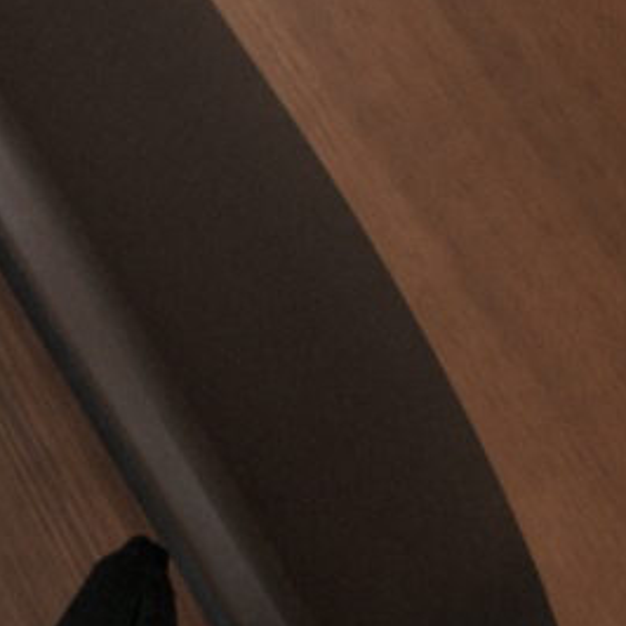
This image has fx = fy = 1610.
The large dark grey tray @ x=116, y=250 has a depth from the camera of 8.0cm.
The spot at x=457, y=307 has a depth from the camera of 41.1cm.
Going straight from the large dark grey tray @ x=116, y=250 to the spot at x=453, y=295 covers 33.5cm.
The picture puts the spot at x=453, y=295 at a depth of 41.2cm.
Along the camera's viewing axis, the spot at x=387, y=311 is 8.9cm out.
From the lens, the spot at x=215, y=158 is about 8.7cm away.
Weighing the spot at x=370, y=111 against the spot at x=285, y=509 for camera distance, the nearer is the spot at x=285, y=509.
